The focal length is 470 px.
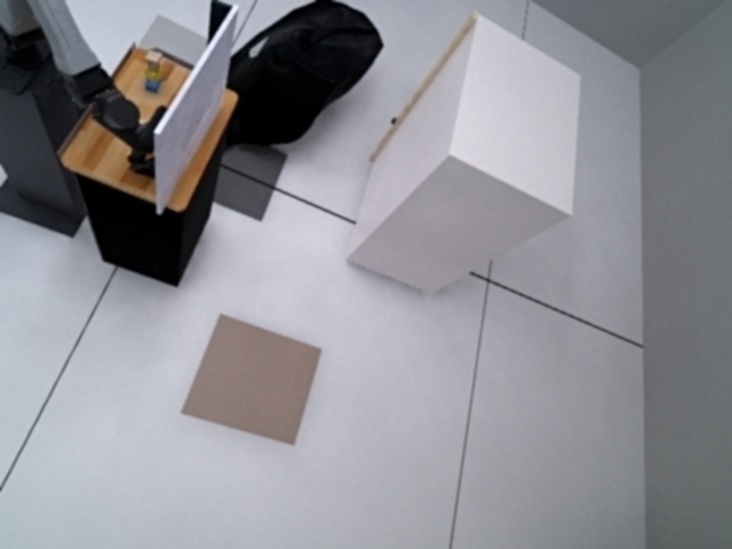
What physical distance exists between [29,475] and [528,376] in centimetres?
206.0

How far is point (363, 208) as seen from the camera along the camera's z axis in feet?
7.062

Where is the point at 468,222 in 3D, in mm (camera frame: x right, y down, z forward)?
(352, -179, 1611)

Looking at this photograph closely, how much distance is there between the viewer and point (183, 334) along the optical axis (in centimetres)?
178.0

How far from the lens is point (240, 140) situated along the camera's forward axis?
6.779 feet

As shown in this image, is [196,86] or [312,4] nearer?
[196,86]

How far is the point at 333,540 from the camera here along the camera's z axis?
175.1 cm

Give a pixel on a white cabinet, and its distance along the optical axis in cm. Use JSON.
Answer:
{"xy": [494, 129], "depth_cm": 143.5}

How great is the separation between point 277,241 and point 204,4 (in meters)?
1.277

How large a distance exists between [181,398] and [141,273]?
0.482 meters

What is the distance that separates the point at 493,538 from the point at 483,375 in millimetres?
682

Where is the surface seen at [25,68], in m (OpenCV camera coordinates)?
(-0.799, -0.485, 1.100)

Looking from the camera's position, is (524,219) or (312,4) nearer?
(524,219)

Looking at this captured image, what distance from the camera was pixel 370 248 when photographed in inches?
76.86

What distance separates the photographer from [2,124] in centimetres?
127.0

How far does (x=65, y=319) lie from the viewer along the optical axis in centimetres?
164.9

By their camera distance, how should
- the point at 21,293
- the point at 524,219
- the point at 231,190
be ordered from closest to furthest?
1. the point at 524,219
2. the point at 21,293
3. the point at 231,190

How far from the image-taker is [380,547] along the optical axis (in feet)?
5.927
